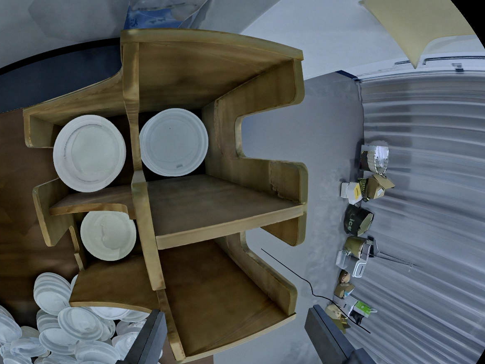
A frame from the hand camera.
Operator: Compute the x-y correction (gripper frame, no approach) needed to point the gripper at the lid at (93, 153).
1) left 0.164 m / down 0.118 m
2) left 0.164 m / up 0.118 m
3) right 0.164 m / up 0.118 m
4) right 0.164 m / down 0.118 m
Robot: 2)
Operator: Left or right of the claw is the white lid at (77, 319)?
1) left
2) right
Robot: 1)
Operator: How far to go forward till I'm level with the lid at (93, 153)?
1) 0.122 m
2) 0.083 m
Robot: 1)
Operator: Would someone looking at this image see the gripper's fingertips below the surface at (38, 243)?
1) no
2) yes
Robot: 2)
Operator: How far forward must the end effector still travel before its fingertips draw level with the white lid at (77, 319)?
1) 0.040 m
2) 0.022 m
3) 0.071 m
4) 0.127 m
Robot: 4)
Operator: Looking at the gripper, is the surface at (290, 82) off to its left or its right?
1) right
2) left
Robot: 1)
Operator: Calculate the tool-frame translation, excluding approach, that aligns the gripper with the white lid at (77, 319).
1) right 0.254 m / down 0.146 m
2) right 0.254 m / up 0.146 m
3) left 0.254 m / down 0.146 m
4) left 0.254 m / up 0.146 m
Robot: 3)
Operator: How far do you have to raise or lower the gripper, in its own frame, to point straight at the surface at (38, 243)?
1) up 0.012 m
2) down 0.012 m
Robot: 2)
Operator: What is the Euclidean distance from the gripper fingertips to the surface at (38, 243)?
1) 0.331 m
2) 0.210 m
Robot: 1)
